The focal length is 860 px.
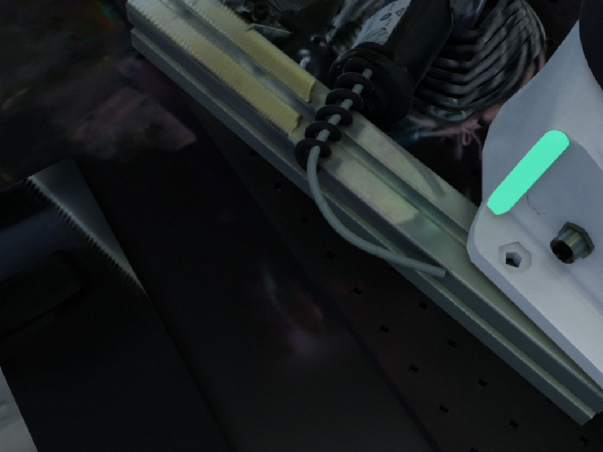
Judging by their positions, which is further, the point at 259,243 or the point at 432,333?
the point at 259,243

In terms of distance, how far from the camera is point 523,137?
38.8 cm

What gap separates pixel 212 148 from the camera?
19.83 inches

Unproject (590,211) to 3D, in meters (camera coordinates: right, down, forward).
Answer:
(0.122, -0.006, 0.363)

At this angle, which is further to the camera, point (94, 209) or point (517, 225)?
point (94, 209)

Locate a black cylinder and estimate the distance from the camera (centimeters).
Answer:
[426, 26], 48.0 centimeters

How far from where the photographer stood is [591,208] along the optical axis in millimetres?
361

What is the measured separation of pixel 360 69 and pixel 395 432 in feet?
0.632

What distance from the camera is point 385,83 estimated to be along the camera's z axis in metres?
0.464

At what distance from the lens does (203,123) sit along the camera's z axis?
0.505 meters

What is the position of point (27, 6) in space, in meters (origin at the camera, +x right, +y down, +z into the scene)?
(-0.173, -0.138, 0.541)

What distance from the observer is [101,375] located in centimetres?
43.1

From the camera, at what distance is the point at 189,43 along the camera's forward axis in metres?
0.472

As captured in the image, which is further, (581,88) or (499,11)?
(499,11)

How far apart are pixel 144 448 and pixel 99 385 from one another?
0.130 ft

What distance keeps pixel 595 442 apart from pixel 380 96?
0.209 metres

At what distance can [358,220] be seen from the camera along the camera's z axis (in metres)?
0.456

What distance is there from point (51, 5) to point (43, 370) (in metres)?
0.241
